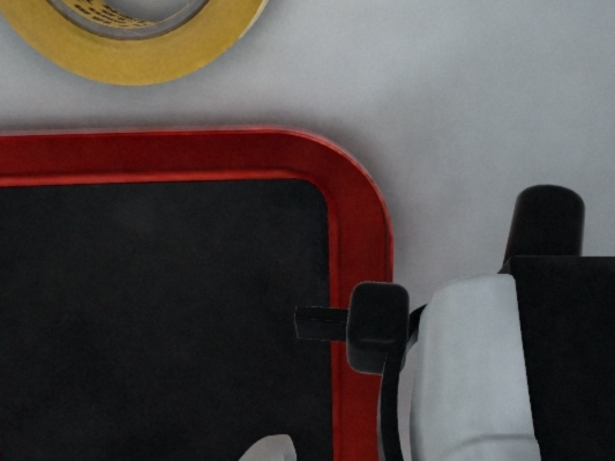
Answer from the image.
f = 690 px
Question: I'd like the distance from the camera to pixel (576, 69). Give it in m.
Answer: 0.116 meters.

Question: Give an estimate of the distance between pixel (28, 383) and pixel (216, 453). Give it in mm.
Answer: 39 millimeters.

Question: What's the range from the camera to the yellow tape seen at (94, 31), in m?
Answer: 0.096 meters.

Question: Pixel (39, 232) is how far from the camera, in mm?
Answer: 123 millimeters.

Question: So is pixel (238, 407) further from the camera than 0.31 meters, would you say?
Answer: Nope.

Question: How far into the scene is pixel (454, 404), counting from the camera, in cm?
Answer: 4.3 centimeters.

